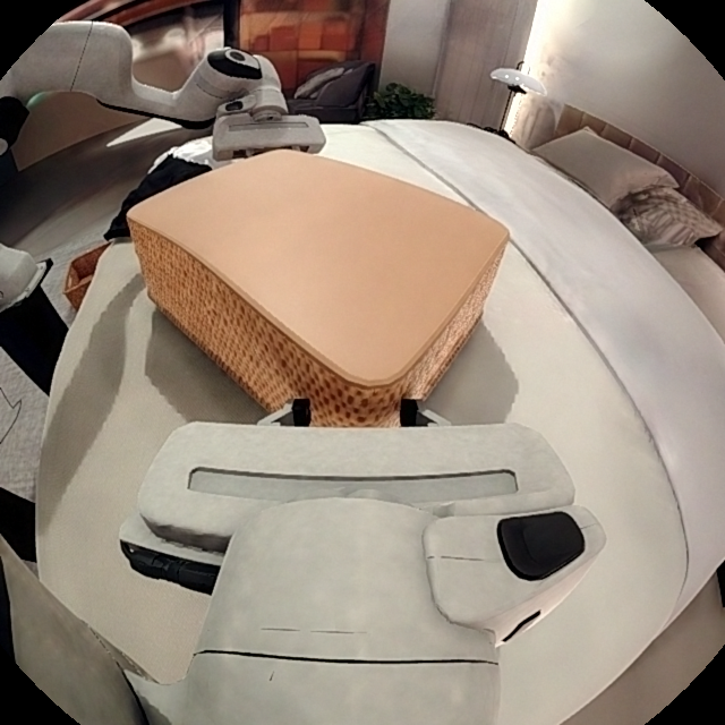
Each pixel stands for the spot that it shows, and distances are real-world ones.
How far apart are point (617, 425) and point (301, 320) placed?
44.1 centimetres

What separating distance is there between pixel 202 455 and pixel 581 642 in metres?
0.390

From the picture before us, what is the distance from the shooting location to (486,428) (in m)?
0.153

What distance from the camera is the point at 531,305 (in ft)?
1.491

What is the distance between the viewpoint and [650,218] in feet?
2.655

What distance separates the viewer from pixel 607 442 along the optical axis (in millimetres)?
320

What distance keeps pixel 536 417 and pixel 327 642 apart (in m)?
0.353

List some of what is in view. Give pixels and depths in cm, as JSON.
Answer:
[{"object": "brown woven box", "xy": [377, 293], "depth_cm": 20.9}]

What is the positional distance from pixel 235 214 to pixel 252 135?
0.276 metres

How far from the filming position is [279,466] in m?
0.129

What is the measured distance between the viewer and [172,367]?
0.340m

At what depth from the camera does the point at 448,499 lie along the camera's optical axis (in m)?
0.114

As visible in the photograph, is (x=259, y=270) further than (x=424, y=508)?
Yes

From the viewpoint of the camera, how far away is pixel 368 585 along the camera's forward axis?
5.6 centimetres

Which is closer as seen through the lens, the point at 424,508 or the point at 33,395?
the point at 424,508

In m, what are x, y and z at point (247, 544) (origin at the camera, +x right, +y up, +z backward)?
(-0.032, -0.050, -0.073)

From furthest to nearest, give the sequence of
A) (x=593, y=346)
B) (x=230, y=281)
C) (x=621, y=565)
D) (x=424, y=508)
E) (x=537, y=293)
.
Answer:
(x=537, y=293), (x=593, y=346), (x=621, y=565), (x=230, y=281), (x=424, y=508)

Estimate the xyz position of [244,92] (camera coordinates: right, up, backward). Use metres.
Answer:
(-0.208, 0.474, -0.384)
